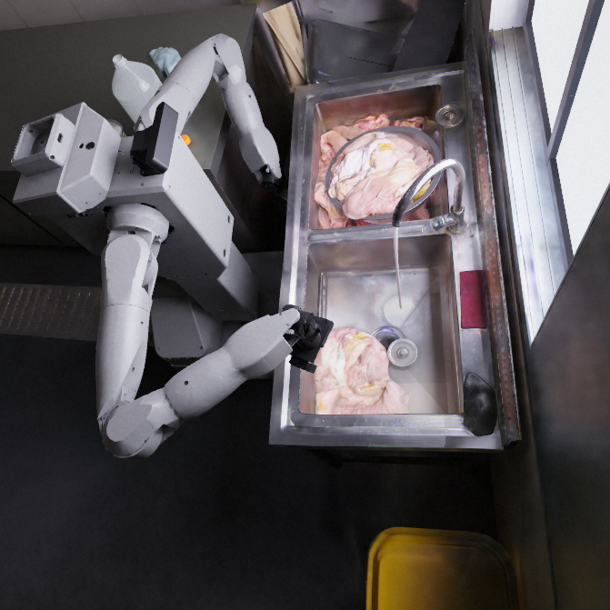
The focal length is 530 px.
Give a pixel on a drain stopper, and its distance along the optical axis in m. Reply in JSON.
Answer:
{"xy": [398, 355], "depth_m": 1.562}

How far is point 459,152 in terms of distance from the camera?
61.41 inches

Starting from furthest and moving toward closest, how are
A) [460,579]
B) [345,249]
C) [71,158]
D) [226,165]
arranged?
[226,165] → [345,249] → [460,579] → [71,158]

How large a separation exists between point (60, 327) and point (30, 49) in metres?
1.291

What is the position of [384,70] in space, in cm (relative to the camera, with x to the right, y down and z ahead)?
(29.1, -86.5, 192.2)

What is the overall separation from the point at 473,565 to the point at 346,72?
1.596 meters

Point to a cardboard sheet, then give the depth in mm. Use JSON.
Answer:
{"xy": [289, 46], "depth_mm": 1943}

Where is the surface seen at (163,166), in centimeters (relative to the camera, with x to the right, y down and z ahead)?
(-31.8, -31.0, 116.3)

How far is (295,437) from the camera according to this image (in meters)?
1.342

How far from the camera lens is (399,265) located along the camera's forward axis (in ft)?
5.436

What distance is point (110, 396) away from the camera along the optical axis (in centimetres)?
114.7

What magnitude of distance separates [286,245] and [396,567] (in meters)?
0.915

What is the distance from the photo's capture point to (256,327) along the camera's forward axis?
44.69 inches

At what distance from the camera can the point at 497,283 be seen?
126.0cm

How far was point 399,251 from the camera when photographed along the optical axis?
1.575 metres

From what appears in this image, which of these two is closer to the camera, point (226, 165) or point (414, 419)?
point (414, 419)

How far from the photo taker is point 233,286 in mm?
1809

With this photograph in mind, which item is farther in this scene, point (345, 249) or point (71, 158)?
point (345, 249)

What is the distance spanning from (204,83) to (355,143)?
0.511 metres
